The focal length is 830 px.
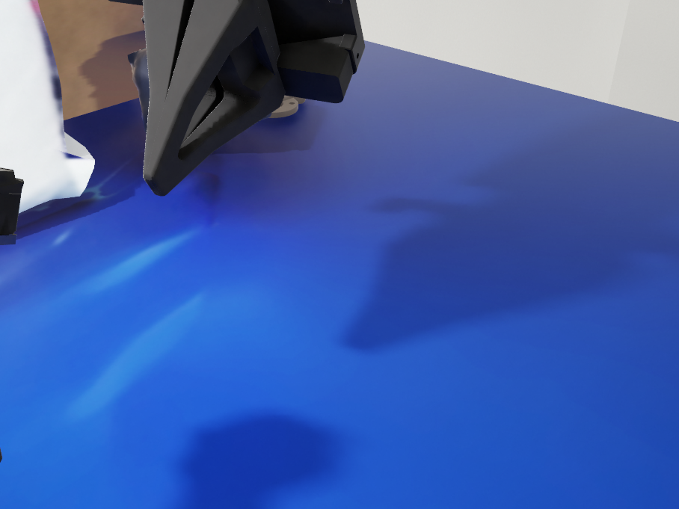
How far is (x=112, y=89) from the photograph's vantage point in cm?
66.9

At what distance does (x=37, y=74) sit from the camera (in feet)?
1.490

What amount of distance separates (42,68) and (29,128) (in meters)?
0.038

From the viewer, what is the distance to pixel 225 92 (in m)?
0.355

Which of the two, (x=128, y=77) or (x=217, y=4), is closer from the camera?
(x=217, y=4)

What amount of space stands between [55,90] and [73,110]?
0.191 metres

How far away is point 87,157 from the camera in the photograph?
47.6 cm

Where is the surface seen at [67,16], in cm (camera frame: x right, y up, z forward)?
(-20.2, 17.6, 61.3)

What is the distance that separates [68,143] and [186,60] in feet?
0.624

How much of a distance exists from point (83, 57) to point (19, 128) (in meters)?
0.214

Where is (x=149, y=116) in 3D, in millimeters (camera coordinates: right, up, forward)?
(-72, 52, 314)

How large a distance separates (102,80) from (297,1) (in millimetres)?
358

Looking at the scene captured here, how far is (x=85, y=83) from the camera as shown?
64.6 centimetres

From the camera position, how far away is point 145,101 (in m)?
0.538

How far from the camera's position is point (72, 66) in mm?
631

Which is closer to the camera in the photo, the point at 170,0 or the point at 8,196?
the point at 8,196

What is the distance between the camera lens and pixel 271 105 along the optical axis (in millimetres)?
360

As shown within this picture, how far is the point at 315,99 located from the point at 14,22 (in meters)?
0.193

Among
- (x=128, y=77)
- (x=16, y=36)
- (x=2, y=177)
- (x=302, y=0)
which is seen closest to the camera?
(x=2, y=177)

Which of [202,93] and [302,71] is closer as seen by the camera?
[202,93]

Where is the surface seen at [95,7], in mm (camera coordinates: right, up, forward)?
(-186, 188, 629)

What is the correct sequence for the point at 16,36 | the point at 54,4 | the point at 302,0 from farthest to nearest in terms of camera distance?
the point at 54,4
the point at 16,36
the point at 302,0

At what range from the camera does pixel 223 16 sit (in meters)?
0.310
